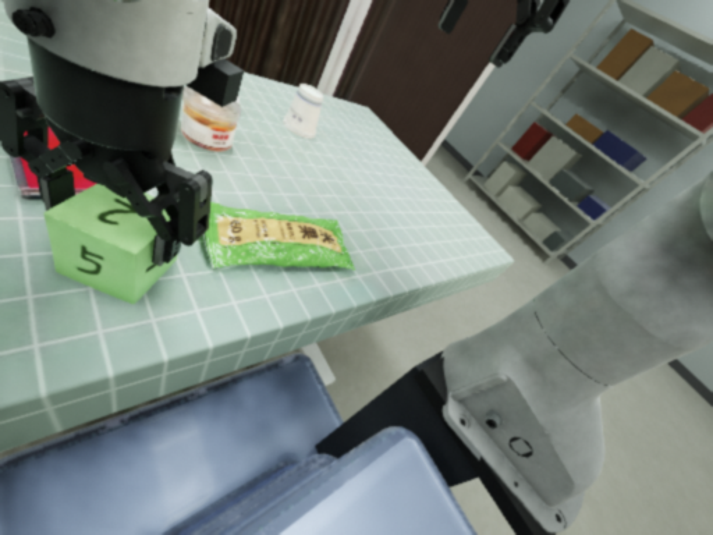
What depth would a depth sensor at the camera report for the clear jar at (202,137)? Tell me briefly.

I'd estimate 0.493m.

For this image, determine the depth of the spot at (426,131). Tell me briefly.

Maybe 1.337m.

distance camera the spot at (206,237)
Tell me briefly.

That's 0.377m.

The spot at (277,130) and the spot at (390,390): which one is nearer to the camera? Tell me briefly.

Pretty sure it's the spot at (390,390).

